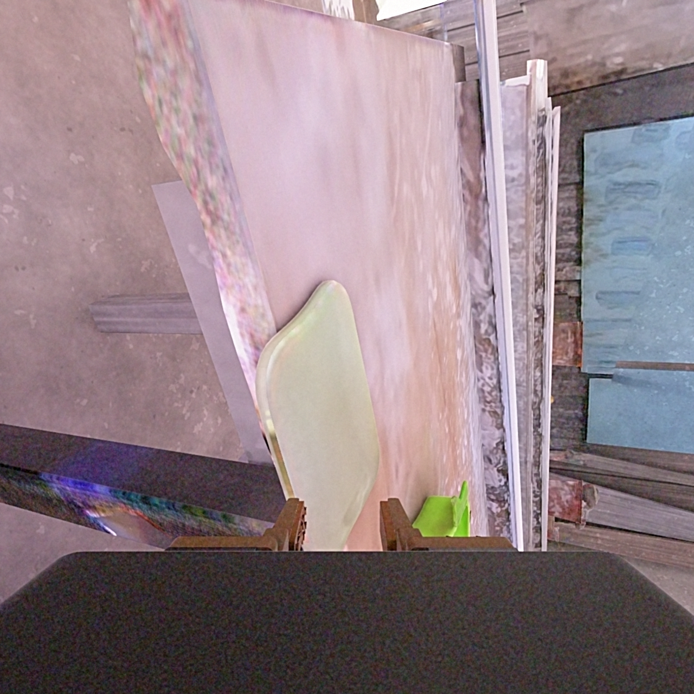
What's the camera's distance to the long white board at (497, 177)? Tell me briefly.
The depth is 26.3 inches.

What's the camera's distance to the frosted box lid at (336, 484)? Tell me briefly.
The depth is 12.6 inches.

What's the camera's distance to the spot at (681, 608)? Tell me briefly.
The depth is 3.6 inches.

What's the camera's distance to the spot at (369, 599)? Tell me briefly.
The depth is 3.6 inches.

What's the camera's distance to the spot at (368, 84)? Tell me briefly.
The depth is 14.9 inches.

